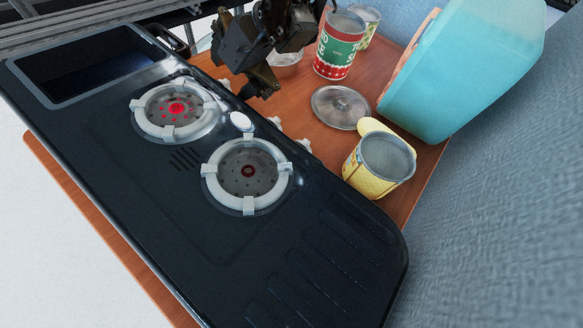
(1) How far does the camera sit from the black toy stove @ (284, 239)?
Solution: 186 millimeters
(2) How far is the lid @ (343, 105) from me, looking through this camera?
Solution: 327 millimeters
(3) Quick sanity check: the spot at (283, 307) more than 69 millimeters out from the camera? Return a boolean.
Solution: true
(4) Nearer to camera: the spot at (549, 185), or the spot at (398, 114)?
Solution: the spot at (549, 185)
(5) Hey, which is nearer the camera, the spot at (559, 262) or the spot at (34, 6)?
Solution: the spot at (559, 262)
